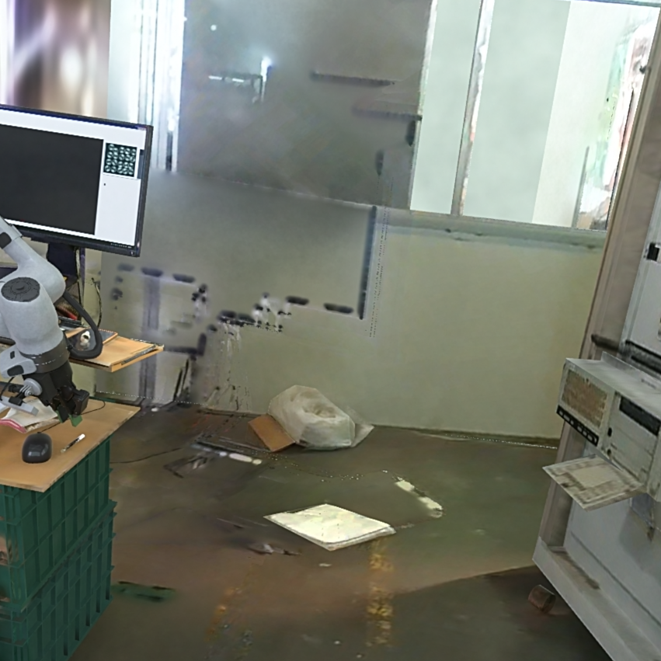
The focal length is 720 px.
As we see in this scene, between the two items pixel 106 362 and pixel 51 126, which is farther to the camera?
pixel 51 126

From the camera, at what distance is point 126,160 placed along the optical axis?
1.748 meters

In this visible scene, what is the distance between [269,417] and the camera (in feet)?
10.420

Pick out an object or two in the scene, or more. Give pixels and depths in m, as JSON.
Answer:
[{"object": "plastic bag", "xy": [293, 412], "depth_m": 3.089}, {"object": "black computer mouse", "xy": [36, 448], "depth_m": 1.466}, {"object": "small carton", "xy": [267, 438], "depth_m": 3.060}, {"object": "black monitor", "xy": [19, 172], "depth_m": 1.817}, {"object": "flat white slab", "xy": [307, 521], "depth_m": 2.511}]

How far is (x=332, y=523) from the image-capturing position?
8.241ft

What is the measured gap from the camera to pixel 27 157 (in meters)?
1.806

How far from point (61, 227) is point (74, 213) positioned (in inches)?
2.07

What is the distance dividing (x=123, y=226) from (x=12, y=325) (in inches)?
20.06

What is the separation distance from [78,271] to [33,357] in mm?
551

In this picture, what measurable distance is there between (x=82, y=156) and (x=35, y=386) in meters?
0.651

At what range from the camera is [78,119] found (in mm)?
1760

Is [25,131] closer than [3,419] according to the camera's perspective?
No

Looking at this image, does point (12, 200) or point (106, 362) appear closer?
point (106, 362)

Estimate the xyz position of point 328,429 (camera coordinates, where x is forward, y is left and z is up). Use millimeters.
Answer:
(3107, 10, -427)

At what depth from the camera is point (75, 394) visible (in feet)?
4.839

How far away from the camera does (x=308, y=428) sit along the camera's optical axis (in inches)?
121.68

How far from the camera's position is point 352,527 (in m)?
2.500

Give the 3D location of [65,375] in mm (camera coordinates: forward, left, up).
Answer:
(1449, 534, -91)
